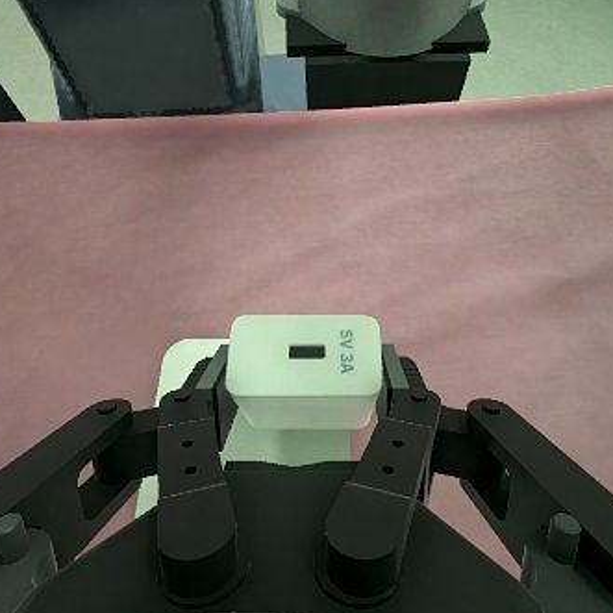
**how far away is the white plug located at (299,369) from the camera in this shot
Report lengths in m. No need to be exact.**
0.14 m from the camera.

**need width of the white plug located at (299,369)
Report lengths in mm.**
That'd be about 50 mm.

